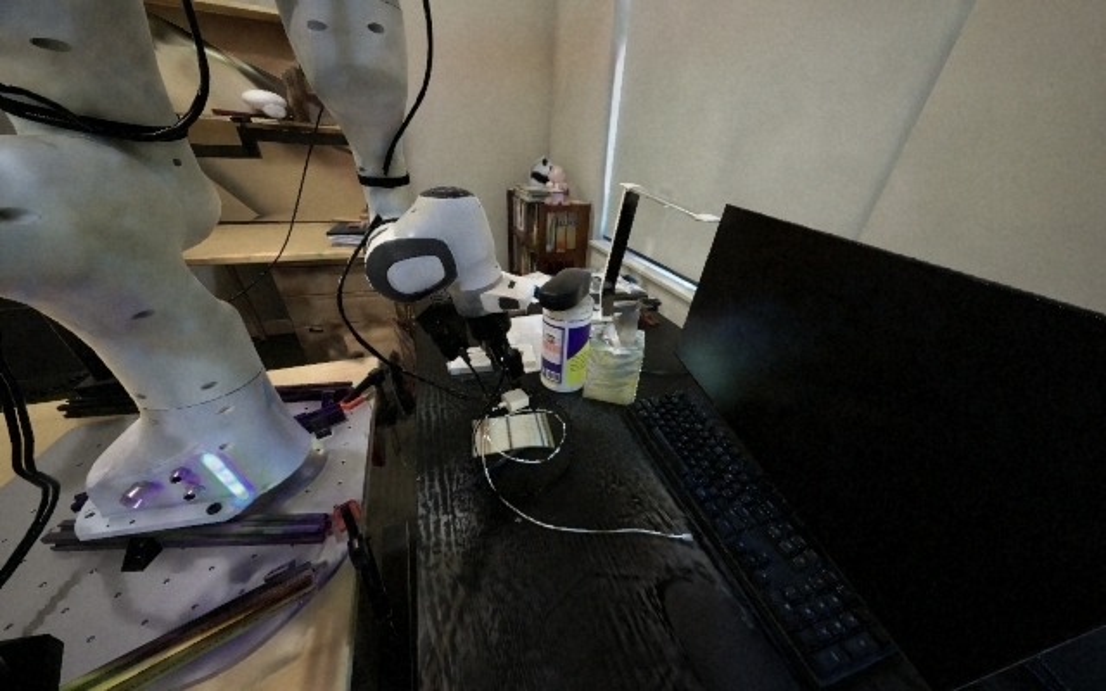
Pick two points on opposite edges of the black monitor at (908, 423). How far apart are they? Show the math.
Real size ≈ 32.8 cm
Opposite edges: (858, 597), (954, 269)
Apparent size = √((954 - 858)² + (597 - 269)²) = 342 px
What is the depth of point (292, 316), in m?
1.669
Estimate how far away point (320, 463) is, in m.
0.520
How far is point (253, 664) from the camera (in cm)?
32.6
